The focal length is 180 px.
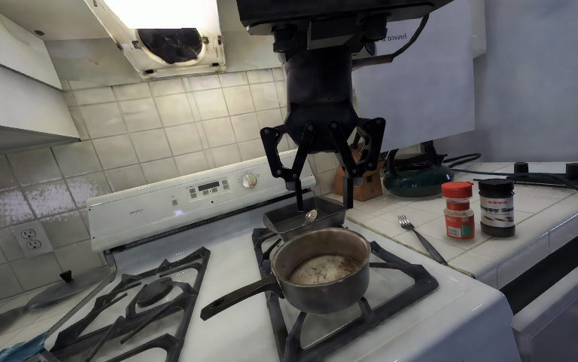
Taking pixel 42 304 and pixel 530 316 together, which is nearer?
pixel 530 316

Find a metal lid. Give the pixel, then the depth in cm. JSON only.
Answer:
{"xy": [45, 299], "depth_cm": 48.1}

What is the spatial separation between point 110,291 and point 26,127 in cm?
47.9

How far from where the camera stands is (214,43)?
58.8 centimetres

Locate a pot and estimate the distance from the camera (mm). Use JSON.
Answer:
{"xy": [326, 262], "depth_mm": 346}

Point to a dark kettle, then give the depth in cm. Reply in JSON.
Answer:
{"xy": [412, 185], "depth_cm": 57.5}

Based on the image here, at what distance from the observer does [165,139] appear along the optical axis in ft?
2.19

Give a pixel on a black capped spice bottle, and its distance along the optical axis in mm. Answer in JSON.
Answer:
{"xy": [496, 222], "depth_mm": 337}

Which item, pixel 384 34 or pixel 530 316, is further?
pixel 530 316

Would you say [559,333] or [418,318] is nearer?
[418,318]

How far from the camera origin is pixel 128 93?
62.4 cm

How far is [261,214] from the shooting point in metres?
0.72

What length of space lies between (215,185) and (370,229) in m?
0.53

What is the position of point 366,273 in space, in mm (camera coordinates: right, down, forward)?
(112, 133, 254)

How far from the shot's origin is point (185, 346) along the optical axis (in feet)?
0.92

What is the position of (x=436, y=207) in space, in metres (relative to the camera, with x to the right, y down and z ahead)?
(0.426, 0.077, 0.507)

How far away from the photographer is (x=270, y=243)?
24.38 inches

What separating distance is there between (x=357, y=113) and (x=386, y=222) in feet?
2.06

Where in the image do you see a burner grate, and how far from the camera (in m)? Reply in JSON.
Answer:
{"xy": [174, 343], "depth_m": 0.276}

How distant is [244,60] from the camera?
0.72 metres

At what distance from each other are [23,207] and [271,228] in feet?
2.69

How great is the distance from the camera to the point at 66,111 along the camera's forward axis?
1.878 feet
